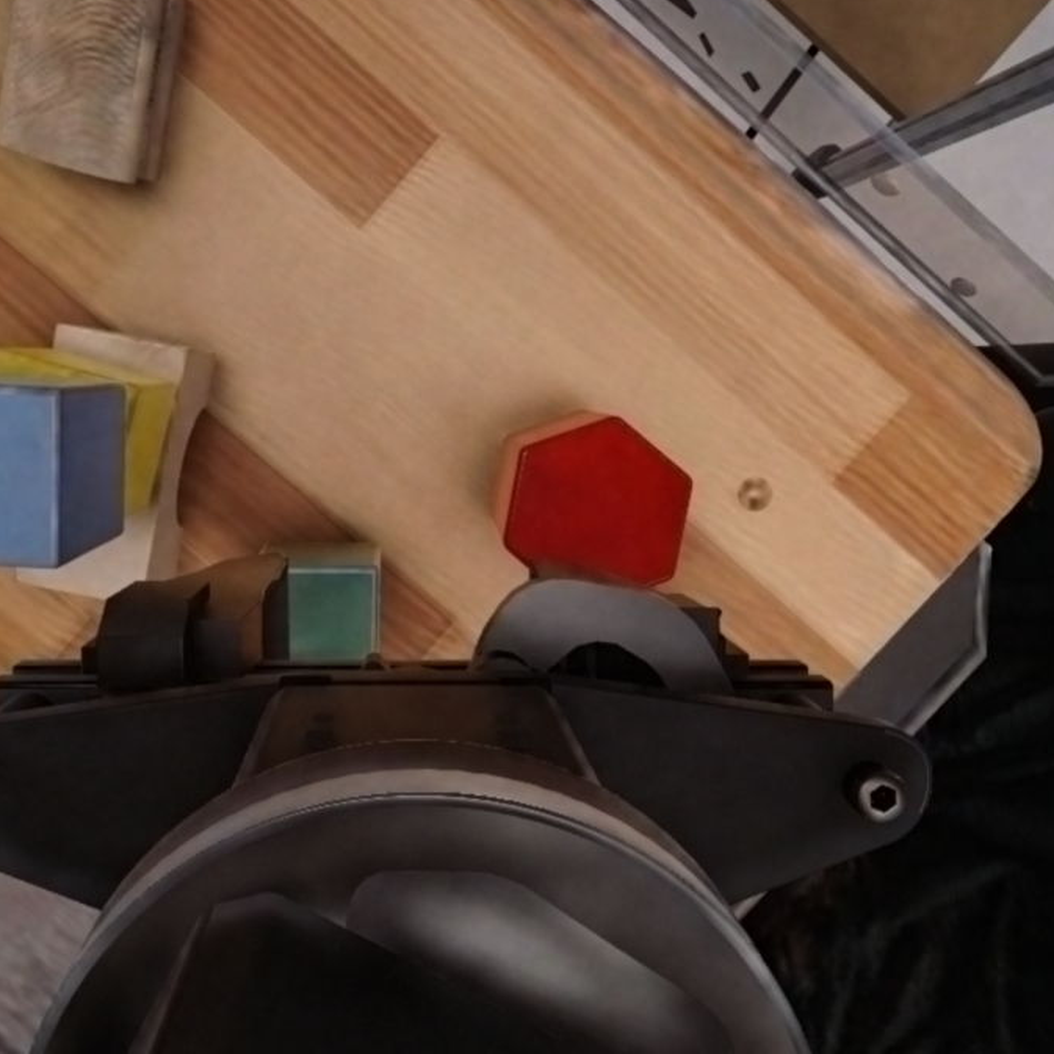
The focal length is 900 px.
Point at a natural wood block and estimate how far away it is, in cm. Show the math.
Pixel: (111, 107)
Opposite edges: (8, 41), (176, 68)
Apparent size = sqrt((176 - 8)^2 + (68 - 41)^2) = 170 px
True size: about 3.7 cm
Distance from the camera = focal length * true size / apparent size = 900 * 3.7 / 170 = 19.6 cm
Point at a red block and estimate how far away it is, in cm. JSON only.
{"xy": [592, 472], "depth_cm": 19.0}
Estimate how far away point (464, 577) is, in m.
0.232
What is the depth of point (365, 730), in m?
0.077
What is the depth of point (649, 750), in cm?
8.9
